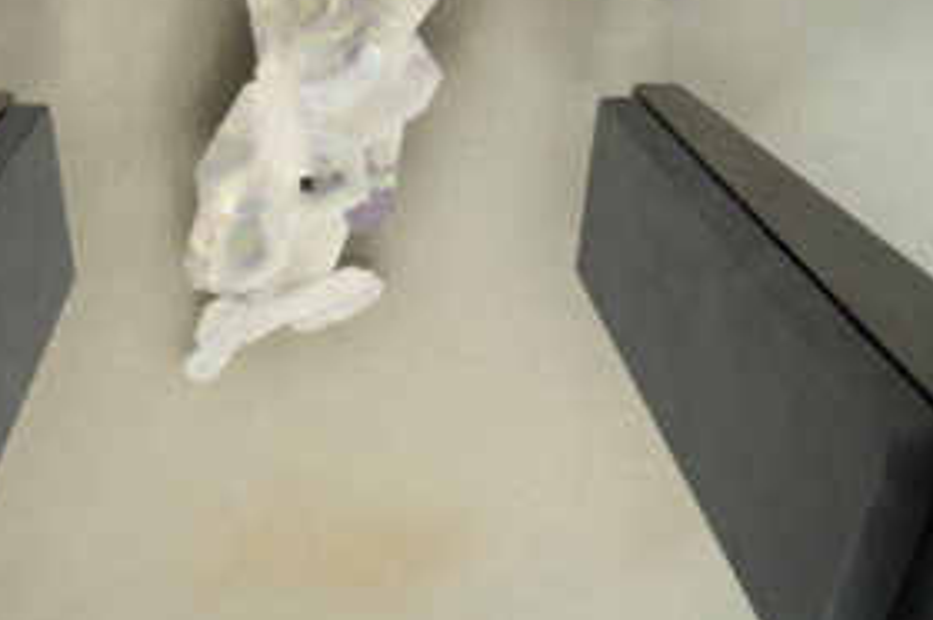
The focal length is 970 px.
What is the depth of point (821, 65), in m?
0.101
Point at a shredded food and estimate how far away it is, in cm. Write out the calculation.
Location: (344, 65)
Edges: (256, 41), (439, 71)
Span in the image = sqrt((439 - 256)**2 + (71 - 41)**2) = 185 px
Real span ~ 1.8 cm
Depth = focal length * real span / span in the image = 970 * 1.8 / 185 = 9.4 cm
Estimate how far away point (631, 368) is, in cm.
7.7
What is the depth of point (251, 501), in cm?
12.9
